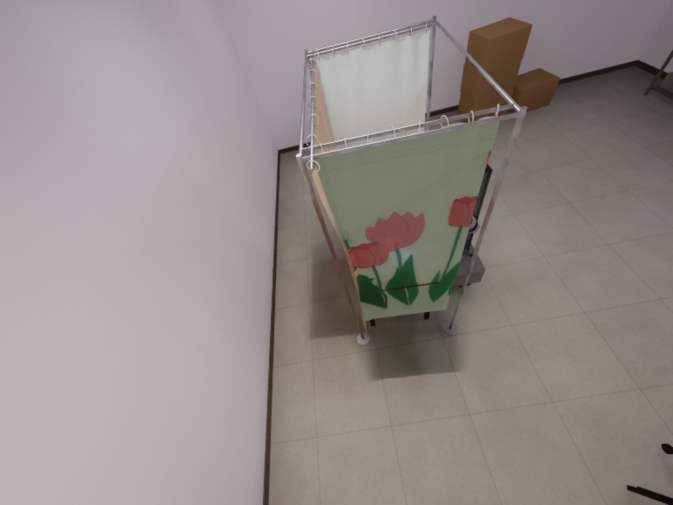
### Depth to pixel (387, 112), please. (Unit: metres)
1.97 m

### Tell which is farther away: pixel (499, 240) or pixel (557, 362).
pixel (499, 240)

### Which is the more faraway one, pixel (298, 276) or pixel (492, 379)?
pixel (298, 276)

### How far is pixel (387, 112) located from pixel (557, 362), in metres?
2.33 m

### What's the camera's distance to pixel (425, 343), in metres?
2.46 m

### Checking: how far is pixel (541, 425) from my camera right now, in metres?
1.97 m

